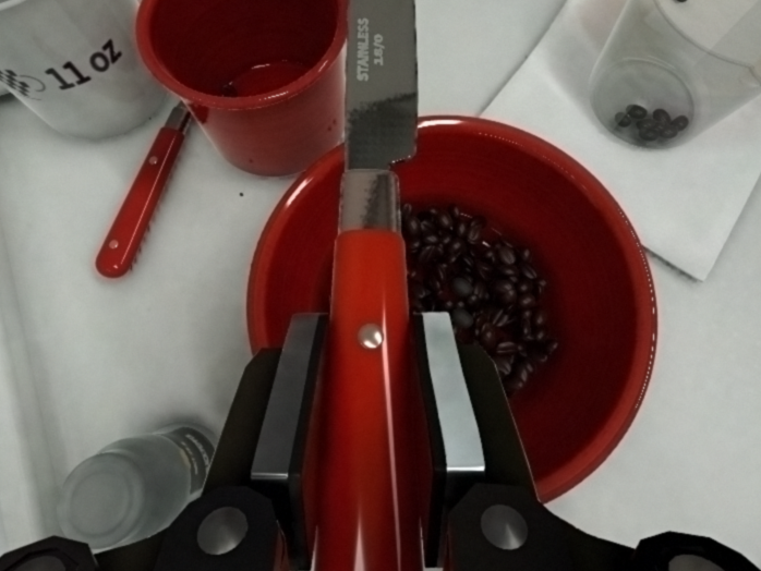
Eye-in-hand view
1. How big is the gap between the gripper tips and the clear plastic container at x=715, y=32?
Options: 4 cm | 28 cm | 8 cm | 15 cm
28 cm
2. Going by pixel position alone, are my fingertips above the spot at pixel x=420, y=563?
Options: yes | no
yes
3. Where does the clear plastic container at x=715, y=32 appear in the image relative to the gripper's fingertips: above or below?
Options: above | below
above
